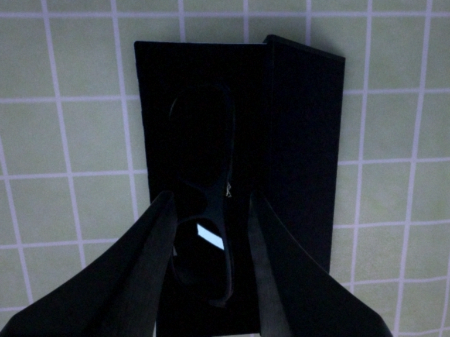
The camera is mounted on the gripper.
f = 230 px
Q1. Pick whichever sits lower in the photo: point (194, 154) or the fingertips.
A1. The fingertips

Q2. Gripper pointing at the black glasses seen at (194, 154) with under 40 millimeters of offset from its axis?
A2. Yep

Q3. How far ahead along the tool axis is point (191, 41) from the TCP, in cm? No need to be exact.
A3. 7 centimeters

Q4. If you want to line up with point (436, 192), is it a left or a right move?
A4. Right

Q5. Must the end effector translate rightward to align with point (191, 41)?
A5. Nope

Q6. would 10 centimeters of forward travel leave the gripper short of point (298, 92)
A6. Nope

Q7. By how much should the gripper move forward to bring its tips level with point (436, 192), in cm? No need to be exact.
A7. 4 centimeters

